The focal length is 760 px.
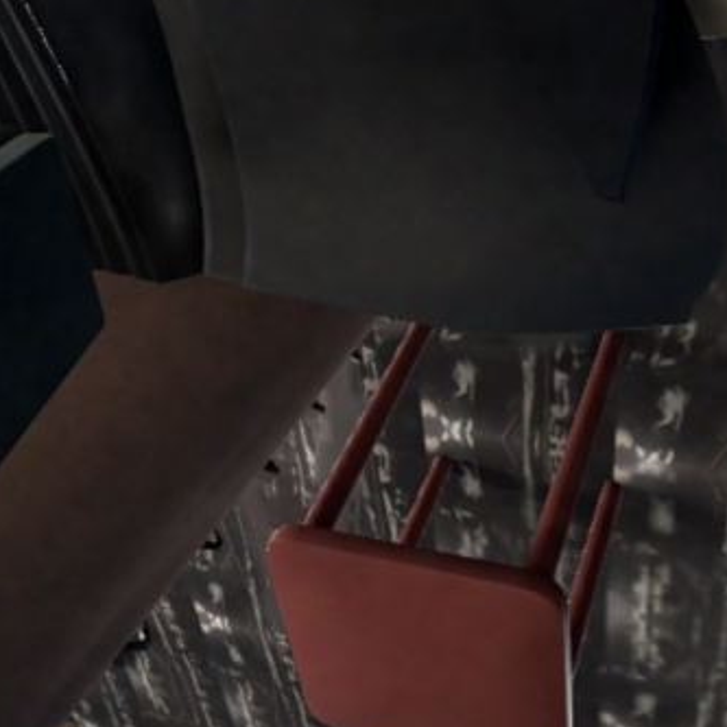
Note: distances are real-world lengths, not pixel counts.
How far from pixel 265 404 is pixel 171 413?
70mm

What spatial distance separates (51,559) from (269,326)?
6.76 inches

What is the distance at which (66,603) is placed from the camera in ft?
1.052

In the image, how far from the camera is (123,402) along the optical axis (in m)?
0.359

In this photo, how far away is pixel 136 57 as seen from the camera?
10.4 centimetres

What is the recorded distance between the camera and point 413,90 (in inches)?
3.92

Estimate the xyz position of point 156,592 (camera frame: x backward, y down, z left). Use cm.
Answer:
(-38.1, 10.6, 9.5)

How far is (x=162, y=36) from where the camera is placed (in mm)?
104

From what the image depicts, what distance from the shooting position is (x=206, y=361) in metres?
0.399

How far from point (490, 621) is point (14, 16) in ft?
2.254

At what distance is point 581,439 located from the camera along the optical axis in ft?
2.719

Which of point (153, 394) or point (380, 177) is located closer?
point (380, 177)

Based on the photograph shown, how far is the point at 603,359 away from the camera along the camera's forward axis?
93.6 centimetres

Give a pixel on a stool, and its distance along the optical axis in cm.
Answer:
[418, 647], 77.2 cm

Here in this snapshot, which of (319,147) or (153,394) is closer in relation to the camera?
(319,147)

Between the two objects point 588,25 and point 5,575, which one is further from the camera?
point 5,575

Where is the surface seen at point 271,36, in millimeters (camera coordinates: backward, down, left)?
(-98, -43, 12)

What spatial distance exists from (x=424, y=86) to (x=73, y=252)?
0.050m
